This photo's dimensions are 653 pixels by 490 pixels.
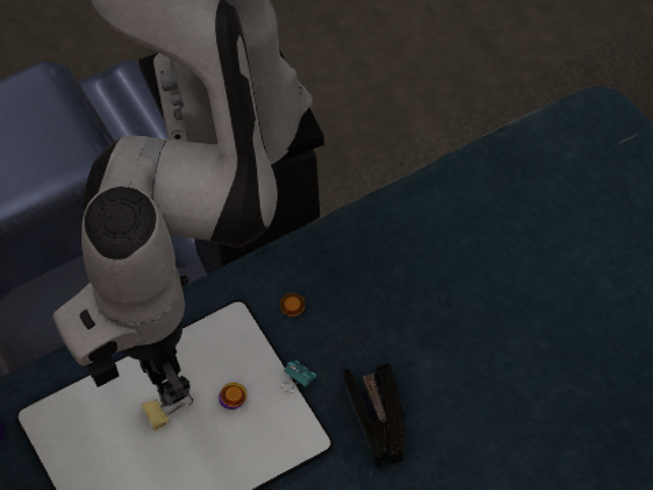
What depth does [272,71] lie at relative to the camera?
7.288ft

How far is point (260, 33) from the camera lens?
2154 millimetres

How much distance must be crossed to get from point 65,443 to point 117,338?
29.5cm

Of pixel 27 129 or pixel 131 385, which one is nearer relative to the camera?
pixel 131 385

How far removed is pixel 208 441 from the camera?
215.2cm

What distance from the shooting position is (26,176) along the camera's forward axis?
7.593 ft

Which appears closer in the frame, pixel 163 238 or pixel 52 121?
pixel 163 238

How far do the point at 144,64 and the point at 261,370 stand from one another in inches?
17.98

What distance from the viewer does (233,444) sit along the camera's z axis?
2.149 m

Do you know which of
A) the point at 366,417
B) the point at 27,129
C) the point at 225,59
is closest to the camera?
the point at 225,59

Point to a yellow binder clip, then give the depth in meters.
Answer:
(155, 418), 2.156 meters

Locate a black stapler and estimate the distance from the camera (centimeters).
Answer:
(384, 396), 215.0 centimeters

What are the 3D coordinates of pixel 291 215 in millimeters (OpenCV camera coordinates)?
(-45, -38, 2449)

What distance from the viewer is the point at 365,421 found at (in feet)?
6.998

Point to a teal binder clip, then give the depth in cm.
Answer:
(305, 379), 217.8 cm

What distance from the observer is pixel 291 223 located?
97.05 inches

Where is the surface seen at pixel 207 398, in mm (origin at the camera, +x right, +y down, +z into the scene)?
(-136, 175, 2180)

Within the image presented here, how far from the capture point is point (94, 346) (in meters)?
1.906

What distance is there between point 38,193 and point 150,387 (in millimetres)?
291

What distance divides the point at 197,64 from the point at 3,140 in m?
0.620
